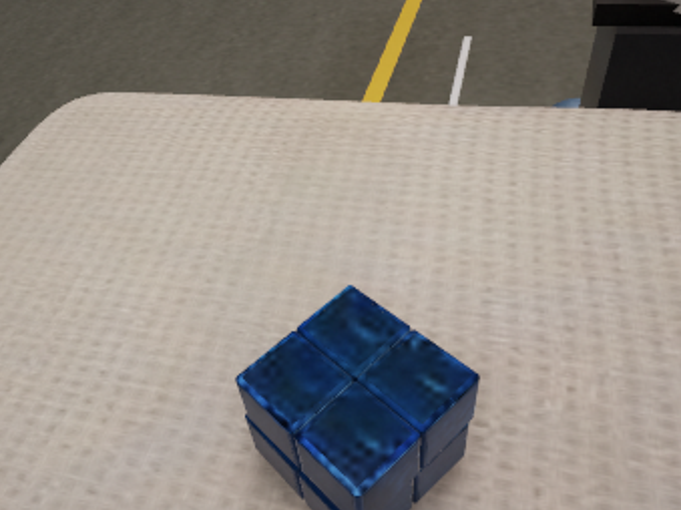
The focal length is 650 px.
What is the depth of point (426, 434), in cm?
20.9
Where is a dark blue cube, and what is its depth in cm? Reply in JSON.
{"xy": [342, 448], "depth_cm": 20.7}
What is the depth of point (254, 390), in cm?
22.8
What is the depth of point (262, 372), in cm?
23.2
